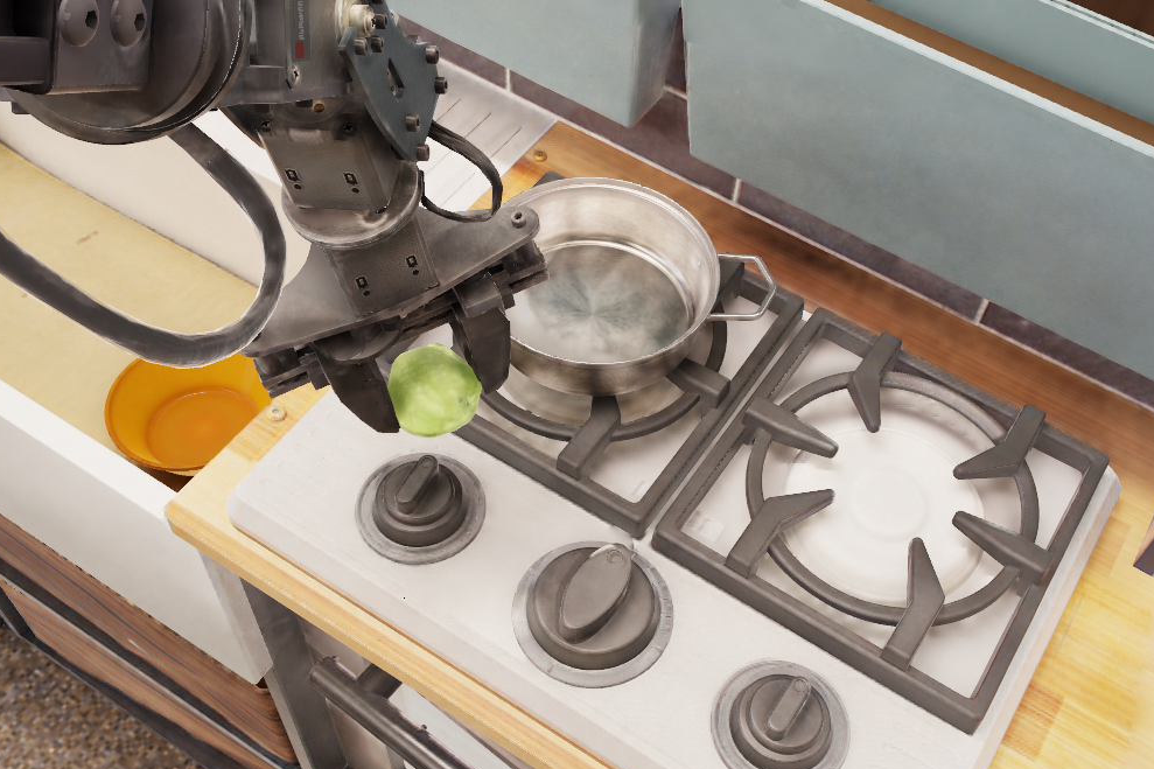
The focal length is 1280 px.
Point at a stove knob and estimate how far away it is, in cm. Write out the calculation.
Position in the image: (569, 599)
Opposite edges: (529, 629), (653, 588)
Size in the image = √((653 - 529)² + (629 - 588)²) = 131 px
Physical size ≈ 4.7 cm
Distance = focal length × physical size / size in the image = 1280 × 4.7 / 131 = 45.9 cm
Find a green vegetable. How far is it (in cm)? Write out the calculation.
Position in the image: (447, 397)
Opposite edges: (422, 346), (448, 432)
Size in the image = √((448 - 422)² + (432 - 346)²) = 90 px
Physical size ≈ 3.1 cm
Distance = focal length × physical size / size in the image = 1280 × 3.1 / 90 = 44.1 cm
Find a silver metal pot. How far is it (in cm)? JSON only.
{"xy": [607, 260], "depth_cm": 54.3}
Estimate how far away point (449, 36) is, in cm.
59.3
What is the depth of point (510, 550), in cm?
48.3
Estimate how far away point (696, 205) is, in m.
0.610
